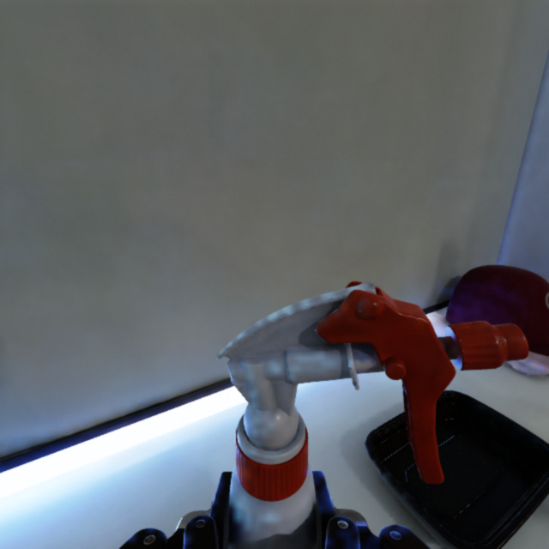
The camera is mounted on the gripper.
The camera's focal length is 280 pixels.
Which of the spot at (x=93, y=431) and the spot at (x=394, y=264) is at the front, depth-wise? The spot at (x=93, y=431)
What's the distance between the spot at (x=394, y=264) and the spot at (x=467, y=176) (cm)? 29.4 centimeters
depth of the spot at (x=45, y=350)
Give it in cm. 32.4 centimeters
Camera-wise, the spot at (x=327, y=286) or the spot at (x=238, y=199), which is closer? The spot at (x=238, y=199)
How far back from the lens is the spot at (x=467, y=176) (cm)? 65.7 centimeters
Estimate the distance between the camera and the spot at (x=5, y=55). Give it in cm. 25.3 centimeters
